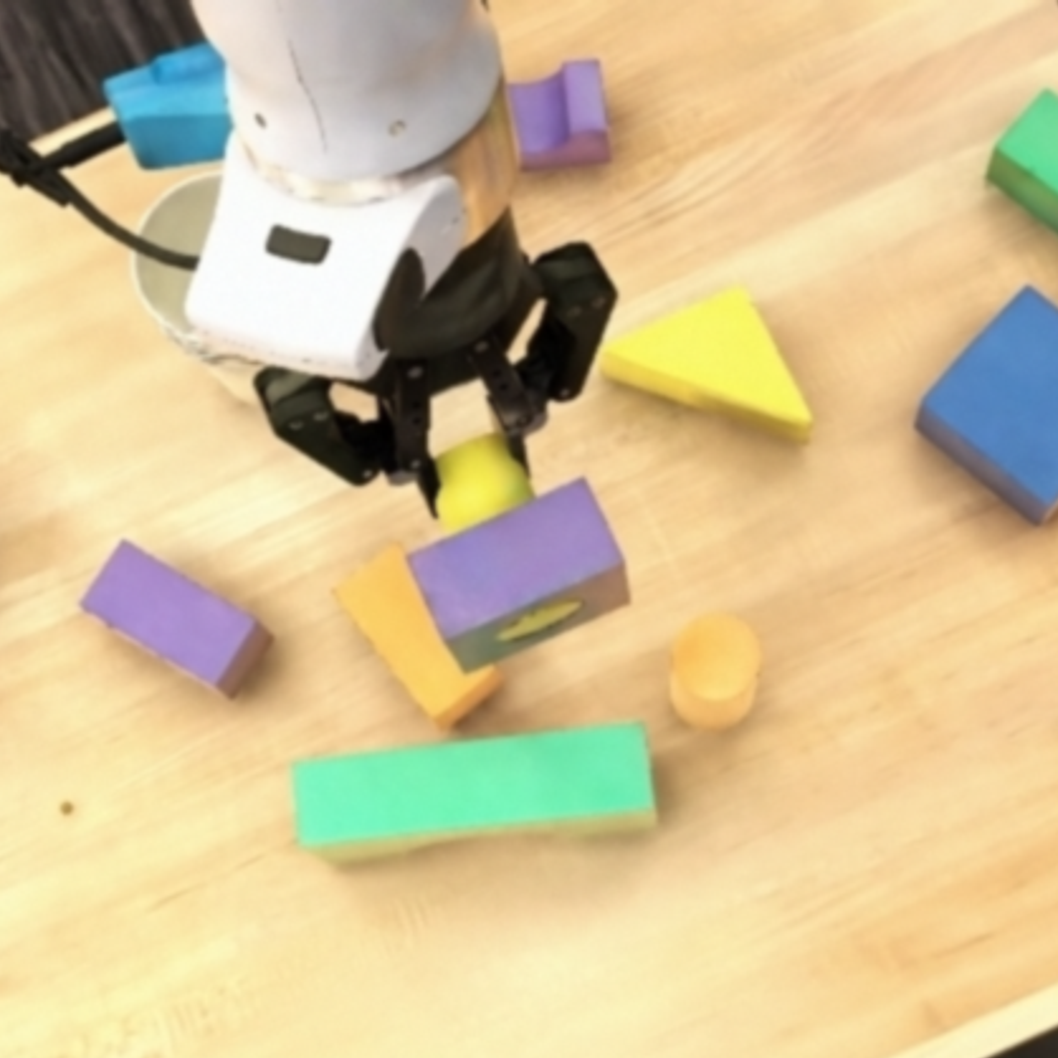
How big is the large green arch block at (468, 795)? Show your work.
True span ≈ 15.2 cm
Endpoints: (296, 815), (652, 775)
Span in the image = sqrt((652 - 296)^2 + (815 - 775)^2) = 358 px
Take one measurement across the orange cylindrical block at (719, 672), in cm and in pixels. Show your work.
True span ≈ 3.7 cm
Endpoints: (671, 672), (758, 672)
Span in the image = 758 - 671 = 87 px
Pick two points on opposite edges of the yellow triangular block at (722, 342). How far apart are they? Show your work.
True span ≈ 5.9 cm
Endpoints: (700, 407), (742, 286)
Span in the image = sqrt((742 - 700)^2 + (407 - 286)^2) = 128 px
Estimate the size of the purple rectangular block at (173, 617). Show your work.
True span ≈ 8.4 cm
Endpoints: (99, 572), (255, 667)
Span in the image = sqrt((255 - 99)^2 + (667 - 572)^2) = 183 px
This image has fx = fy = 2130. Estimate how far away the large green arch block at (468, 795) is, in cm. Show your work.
Distance from the camera = focal length * true span / span in the image = 2130 * 15.2 / 358 = 90.4 cm
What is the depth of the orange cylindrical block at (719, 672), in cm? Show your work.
Distance from the camera = focal length * true span / span in the image = 2130 * 3.7 / 87 = 90.6 cm
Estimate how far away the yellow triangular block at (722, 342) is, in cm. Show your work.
Distance from the camera = focal length * true span / span in the image = 2130 * 5.9 / 128 = 98.2 cm
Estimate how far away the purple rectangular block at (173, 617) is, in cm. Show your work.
Distance from the camera = focal length * true span / span in the image = 2130 * 8.4 / 183 = 97.8 cm
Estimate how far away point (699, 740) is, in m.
0.97
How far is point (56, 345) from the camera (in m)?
1.05
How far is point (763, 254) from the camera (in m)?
1.02
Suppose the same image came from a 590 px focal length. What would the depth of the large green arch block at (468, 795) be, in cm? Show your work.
Distance from the camera = focal length * true span / span in the image = 590 * 15.2 / 358 = 25.1 cm
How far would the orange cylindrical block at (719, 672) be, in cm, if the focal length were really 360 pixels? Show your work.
Distance from the camera = focal length * true span / span in the image = 360 * 3.7 / 87 = 15.3 cm
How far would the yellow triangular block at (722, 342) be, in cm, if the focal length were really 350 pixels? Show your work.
Distance from the camera = focal length * true span / span in the image = 350 * 5.9 / 128 = 16.1 cm
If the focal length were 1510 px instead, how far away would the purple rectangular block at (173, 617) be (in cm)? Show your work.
Distance from the camera = focal length * true span / span in the image = 1510 * 8.4 / 183 = 69.3 cm
